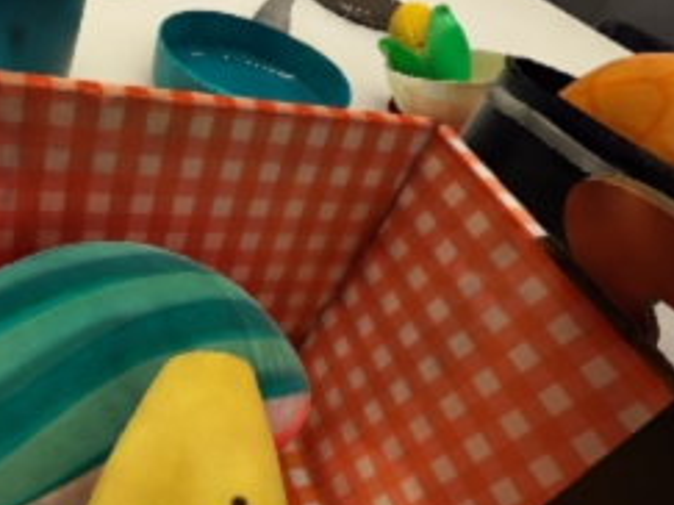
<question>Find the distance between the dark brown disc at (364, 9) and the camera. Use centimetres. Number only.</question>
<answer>52.7</answer>
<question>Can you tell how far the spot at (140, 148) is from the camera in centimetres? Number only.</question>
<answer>12.9</answer>
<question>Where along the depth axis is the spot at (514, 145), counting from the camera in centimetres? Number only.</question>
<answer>26.7</answer>
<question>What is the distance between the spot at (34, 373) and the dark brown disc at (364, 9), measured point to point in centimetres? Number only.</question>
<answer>50.8</answer>
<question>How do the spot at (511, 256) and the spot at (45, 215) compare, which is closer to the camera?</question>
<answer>spot at (45, 215)</answer>
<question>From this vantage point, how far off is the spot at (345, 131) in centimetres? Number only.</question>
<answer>15.7</answer>
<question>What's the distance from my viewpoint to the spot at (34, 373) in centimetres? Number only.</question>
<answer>7.4</answer>
